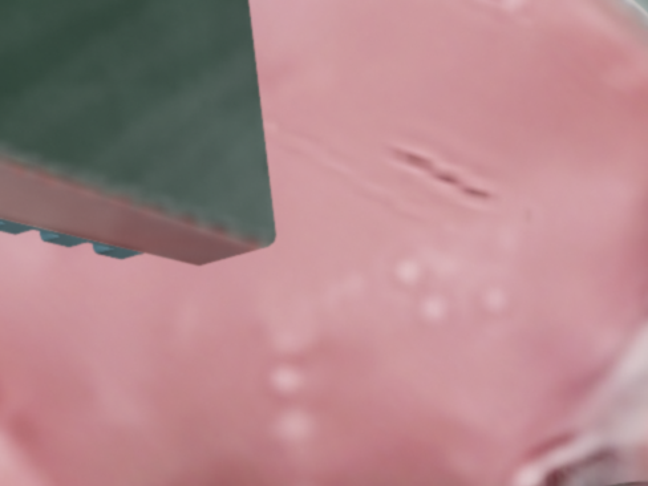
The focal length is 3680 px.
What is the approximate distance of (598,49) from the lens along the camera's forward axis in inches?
15.91

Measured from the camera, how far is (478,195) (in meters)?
0.40

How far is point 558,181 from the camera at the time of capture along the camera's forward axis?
40.4cm

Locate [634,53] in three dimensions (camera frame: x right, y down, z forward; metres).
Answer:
(0.034, -0.021, 0.406)

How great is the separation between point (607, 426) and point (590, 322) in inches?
0.46

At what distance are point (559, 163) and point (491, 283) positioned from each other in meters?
0.01

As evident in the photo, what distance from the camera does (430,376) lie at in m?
0.41

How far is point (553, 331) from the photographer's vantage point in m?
0.41

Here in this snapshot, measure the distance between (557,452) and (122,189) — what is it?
242 mm

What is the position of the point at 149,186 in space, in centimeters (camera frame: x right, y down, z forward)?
(-0.8, -0.3, 17.0)

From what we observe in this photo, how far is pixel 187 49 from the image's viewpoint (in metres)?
0.18

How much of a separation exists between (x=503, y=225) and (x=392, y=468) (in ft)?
0.10

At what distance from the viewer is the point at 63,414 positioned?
0.40m

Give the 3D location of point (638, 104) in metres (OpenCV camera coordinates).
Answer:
(0.035, -0.015, 0.405)

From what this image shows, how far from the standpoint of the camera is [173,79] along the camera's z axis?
6.86 inches

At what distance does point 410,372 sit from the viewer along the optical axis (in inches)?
15.91
